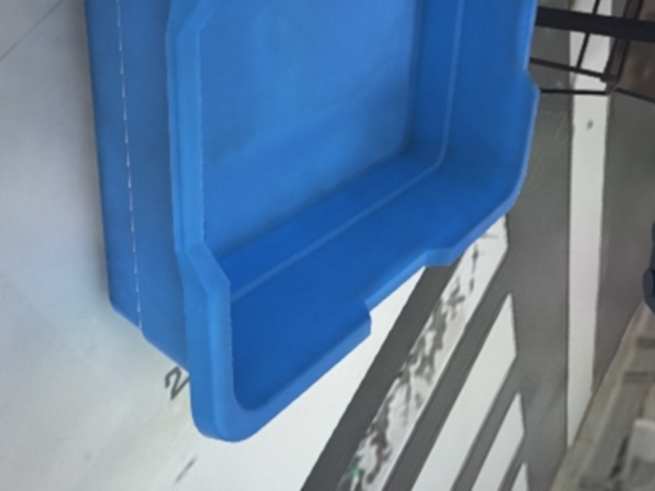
Input: In this photo, does the spot at (x=348, y=198) lie less than 20 cm from the point the shot was taken from? Write 1 for yes and 0 for no.
Output: 0
Input: From the camera, how far is the spot at (x=281, y=398)? A rough figure will do.
Output: 32 cm, roughly.
Input: Tell me the distance between the camera and the spot at (x=154, y=123). A rough figure will do.
Output: The depth is 27 cm.
Input: Depth of the spot at (x=128, y=257) from the viewer? A rough figure will do.
Output: About 31 cm from the camera.
Input: which is deeper the spot at (x=427, y=247) or the spot at (x=183, y=126)
Output: It's the spot at (x=427, y=247).
Input: So how far is the spot at (x=183, y=126) from the spot at (x=281, y=398)? A rough figure will do.
Output: Straight line: 13 cm.
